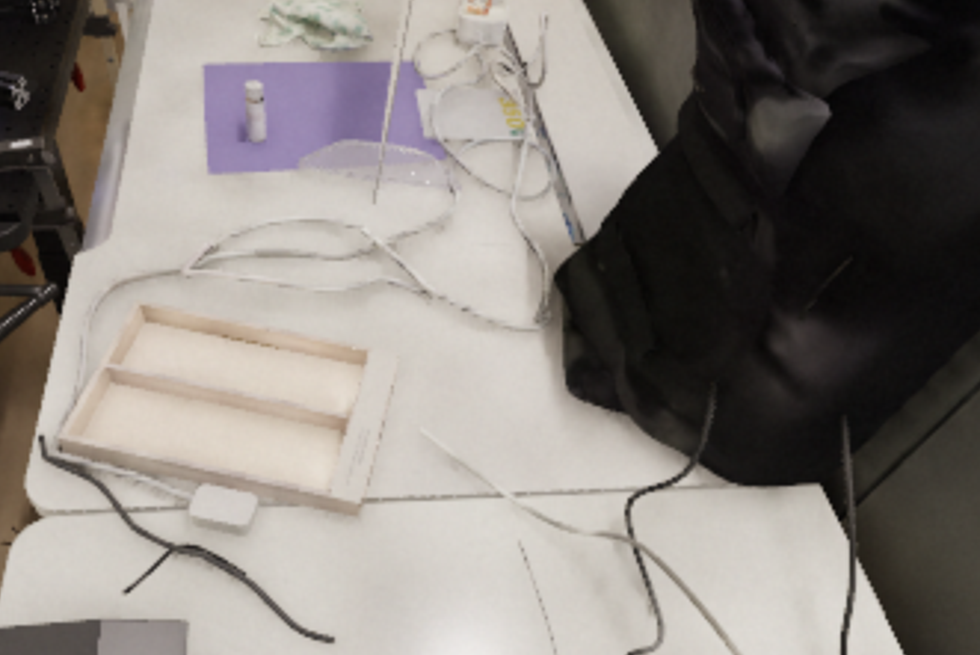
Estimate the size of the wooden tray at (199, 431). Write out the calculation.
Actual size ≈ 28.4 cm
Edges: (94, 373), (381, 436)
Size in the image = √((381 − 94)² + (436 − 373)²) = 294 px
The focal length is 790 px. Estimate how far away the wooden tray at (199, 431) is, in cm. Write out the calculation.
Depth = focal length × actual size / size in the image = 790 × 28.4 / 294 = 76.3 cm
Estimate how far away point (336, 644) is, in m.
0.64
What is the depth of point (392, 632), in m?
0.65
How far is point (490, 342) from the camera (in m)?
0.86
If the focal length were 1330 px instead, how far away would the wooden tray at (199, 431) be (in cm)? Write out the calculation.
Depth = focal length × actual size / size in the image = 1330 × 28.4 / 294 = 128.5 cm
